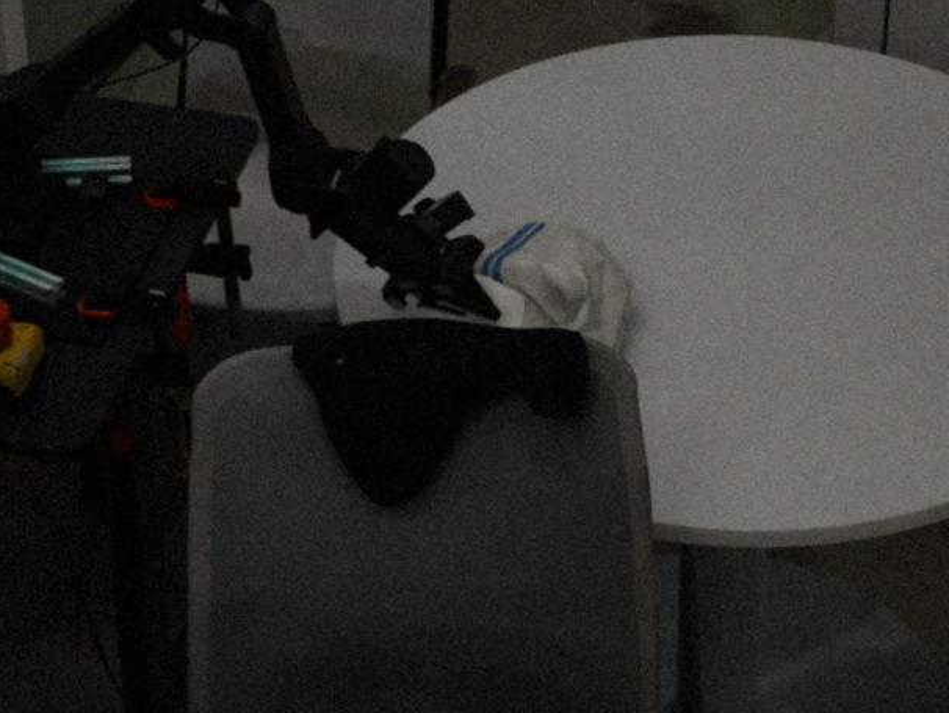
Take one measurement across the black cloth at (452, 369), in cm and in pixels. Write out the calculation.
Physical size ≈ 22.3 cm
Endpoints: (327, 433), (538, 327)
Size in pixels = √((538 − 327)² + (433 − 327)²) = 236 px
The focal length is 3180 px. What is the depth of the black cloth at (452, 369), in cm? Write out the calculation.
Depth = focal length × physical size / size in pixels = 3180 × 22.3 / 236 = 300.5 cm
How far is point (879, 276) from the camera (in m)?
3.497
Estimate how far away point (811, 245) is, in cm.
354.8
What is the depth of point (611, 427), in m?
2.994
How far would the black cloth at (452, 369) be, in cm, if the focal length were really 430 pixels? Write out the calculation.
Depth = focal length × physical size / size in pixels = 430 × 22.3 / 236 = 40.6 cm
